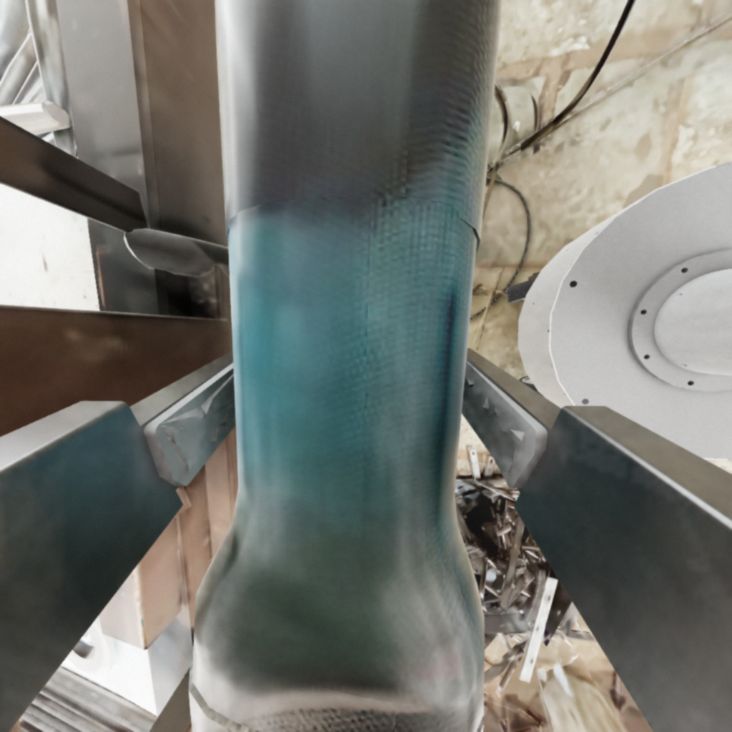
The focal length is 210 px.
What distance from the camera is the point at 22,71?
0.166 metres

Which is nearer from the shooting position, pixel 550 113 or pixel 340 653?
pixel 340 653

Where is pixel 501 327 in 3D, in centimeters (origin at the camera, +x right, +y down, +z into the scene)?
(49.1, -13.9, 76.9)

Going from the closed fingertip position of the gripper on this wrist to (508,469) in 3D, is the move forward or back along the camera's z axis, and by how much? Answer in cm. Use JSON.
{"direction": "back", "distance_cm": 3.2}

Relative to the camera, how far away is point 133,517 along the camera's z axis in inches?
1.33

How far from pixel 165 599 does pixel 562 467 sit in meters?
0.234

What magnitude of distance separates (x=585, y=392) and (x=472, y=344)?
37.8 cm

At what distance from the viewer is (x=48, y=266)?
7.15 inches

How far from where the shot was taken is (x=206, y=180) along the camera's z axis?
0.451 ft

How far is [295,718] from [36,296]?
346 mm

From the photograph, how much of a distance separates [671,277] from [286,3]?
0.682m

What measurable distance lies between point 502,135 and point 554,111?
0.500 ft

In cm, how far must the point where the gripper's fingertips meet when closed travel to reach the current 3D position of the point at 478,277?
86.4

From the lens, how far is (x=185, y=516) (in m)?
0.139

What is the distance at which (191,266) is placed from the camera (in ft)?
0.387

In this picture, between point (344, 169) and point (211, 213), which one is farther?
point (211, 213)

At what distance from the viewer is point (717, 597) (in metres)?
0.019

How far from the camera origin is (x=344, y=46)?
28 mm

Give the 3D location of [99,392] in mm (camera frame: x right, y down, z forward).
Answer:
(-97, 9, 77)

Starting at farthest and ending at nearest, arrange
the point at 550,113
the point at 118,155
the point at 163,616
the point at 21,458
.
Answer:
the point at 550,113
the point at 163,616
the point at 118,155
the point at 21,458

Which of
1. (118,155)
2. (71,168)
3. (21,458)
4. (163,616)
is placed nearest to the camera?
(21,458)

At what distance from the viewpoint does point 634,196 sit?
64.3 cm

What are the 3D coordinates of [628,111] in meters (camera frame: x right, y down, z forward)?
(0.770, -0.745, 0.621)

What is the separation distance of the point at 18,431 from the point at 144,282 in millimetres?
132

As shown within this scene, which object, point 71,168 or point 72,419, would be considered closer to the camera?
point 72,419

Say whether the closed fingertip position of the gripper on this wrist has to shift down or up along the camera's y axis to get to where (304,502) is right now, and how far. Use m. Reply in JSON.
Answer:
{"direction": "down", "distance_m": 0.022}

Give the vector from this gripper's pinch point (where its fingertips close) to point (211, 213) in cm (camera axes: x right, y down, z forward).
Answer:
(-10.0, -10.4, 6.9)
